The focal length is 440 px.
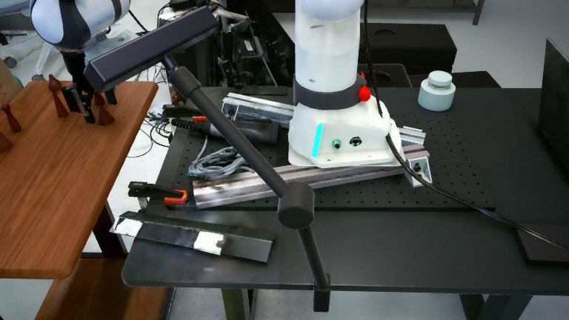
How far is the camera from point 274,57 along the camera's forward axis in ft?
7.07

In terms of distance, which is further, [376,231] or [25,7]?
[25,7]

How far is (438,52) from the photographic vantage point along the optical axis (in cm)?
218.8

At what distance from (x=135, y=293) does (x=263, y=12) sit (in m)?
1.33

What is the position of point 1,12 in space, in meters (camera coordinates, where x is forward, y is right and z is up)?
(2.339, -1.511, 0.784)

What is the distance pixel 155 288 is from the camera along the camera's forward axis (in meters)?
1.48

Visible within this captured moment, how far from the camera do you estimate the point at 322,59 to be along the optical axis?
28.30 inches

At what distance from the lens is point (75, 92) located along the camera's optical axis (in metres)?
0.89

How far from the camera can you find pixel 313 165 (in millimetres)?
833

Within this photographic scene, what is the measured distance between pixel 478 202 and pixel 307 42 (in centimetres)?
43.1

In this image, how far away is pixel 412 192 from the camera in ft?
2.73

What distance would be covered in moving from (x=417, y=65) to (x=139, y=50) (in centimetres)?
198.6

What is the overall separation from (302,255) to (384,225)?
0.16 m

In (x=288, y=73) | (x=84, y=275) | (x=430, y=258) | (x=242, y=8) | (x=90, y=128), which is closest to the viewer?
(x=430, y=258)

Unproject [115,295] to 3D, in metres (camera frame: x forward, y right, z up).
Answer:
(1.467, -0.564, -0.452)

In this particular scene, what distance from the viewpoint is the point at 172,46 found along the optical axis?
1.688ft

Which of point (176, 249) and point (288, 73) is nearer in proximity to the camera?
point (176, 249)

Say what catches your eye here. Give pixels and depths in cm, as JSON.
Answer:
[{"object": "light grey chair", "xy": [47, 48], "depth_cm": 262.7}, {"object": "pale blue-grey cylinder", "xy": [443, 91], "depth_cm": 103.5}, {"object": "dark red short cone", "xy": [107, 118], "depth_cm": 100.7}]
